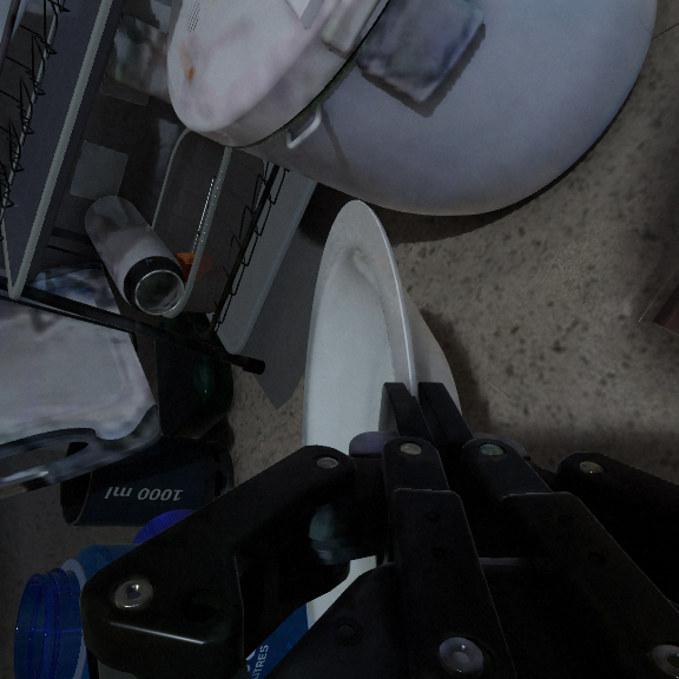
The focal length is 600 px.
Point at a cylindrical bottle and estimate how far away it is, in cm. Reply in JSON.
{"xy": [125, 261], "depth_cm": 64.3}
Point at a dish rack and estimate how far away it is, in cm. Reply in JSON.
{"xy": [70, 83], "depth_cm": 60.8}
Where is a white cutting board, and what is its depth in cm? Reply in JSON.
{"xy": [32, 361], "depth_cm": 62.7}
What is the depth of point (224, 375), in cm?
74.3
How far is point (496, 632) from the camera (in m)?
0.075
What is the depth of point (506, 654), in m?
0.072
